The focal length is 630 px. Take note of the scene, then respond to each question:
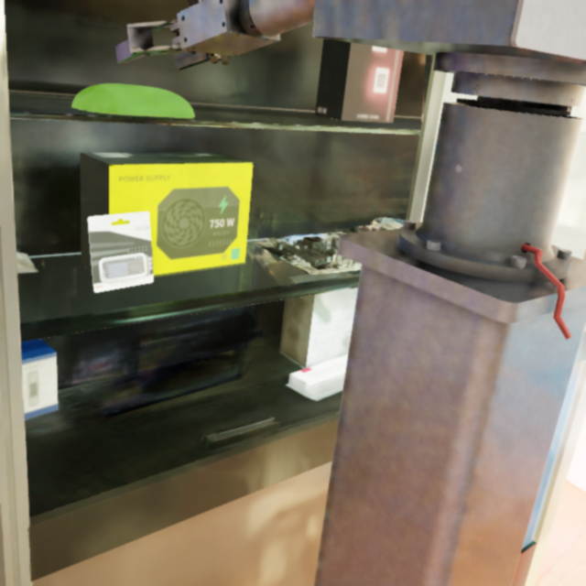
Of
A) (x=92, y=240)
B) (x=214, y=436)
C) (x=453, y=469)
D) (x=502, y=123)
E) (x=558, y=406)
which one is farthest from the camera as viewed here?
(x=214, y=436)

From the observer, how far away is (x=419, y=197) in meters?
1.076

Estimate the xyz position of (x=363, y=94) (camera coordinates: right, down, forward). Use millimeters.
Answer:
(126, -353, 1117)

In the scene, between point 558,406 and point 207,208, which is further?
point 207,208

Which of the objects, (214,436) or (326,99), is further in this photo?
(326,99)

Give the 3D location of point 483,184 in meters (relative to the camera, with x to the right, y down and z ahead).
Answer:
(0.135, -0.077, 0.444)

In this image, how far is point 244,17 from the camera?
0.665 m

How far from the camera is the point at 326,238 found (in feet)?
4.210

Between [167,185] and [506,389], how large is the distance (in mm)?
648

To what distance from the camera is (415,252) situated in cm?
47.5

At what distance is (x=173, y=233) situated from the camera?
3.239 feet

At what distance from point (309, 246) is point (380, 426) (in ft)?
2.332

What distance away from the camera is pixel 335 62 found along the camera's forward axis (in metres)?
1.100

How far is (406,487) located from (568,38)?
0.345 metres

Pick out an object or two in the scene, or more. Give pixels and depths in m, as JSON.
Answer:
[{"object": "yellow power supply box", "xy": [192, 200], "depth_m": 0.990}, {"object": "long white box", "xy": [316, 379], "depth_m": 1.222}, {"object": "white flash drive package", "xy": [133, 257], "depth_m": 0.926}, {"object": "long dark bar", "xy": [249, 430], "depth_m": 1.040}]

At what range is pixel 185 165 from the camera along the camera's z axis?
961 mm

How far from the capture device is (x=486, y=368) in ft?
1.438

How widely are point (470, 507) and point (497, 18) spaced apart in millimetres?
349
